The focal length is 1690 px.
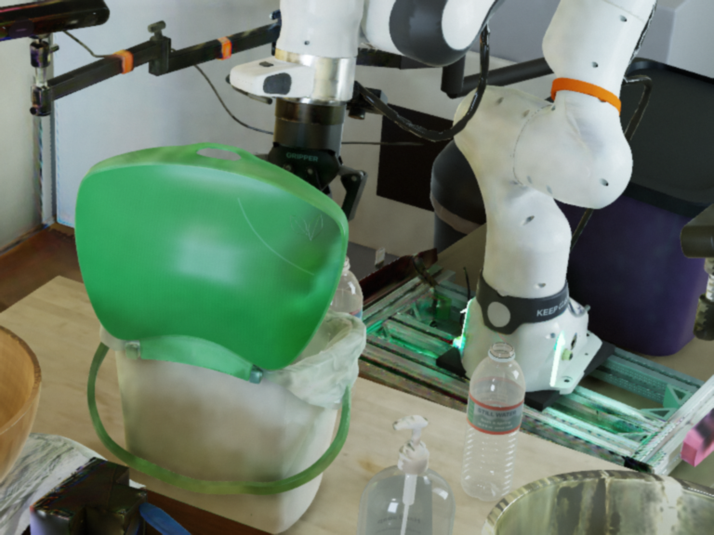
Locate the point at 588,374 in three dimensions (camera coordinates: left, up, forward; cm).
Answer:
(-32.9, -15.2, 240.0)

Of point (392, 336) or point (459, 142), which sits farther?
point (392, 336)

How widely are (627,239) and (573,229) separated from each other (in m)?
0.087

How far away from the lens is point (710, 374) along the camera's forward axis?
243.0cm

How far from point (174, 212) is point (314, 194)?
0.137 meters

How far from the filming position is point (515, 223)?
2.176 meters

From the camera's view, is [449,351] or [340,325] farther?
[449,351]

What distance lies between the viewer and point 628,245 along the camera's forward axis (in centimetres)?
239.4

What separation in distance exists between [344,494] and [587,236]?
694 millimetres

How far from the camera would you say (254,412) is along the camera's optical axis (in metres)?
1.745

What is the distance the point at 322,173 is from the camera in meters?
1.842

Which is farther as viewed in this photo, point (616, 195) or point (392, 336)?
point (392, 336)

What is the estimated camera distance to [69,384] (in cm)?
207.0

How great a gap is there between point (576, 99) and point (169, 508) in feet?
2.600

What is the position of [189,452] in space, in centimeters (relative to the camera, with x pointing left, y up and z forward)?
(17.9, -19.8, 180.9)

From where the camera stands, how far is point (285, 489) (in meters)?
1.768

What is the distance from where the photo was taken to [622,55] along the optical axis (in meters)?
2.115
